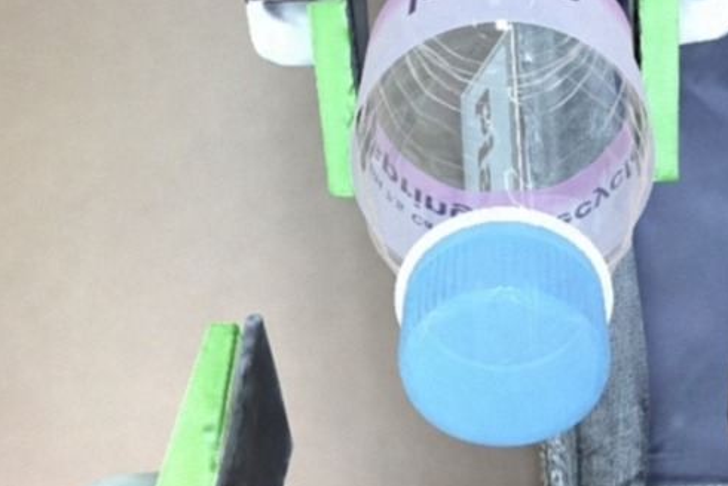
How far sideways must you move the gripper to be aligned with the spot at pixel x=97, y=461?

17.5 centimetres left

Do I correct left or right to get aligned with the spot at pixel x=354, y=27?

left

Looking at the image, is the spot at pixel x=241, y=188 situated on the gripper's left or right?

left

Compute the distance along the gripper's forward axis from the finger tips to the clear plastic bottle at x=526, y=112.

3.0 centimetres

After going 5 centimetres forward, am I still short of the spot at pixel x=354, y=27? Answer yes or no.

yes

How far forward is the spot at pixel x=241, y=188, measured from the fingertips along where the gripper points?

30.8 centimetres

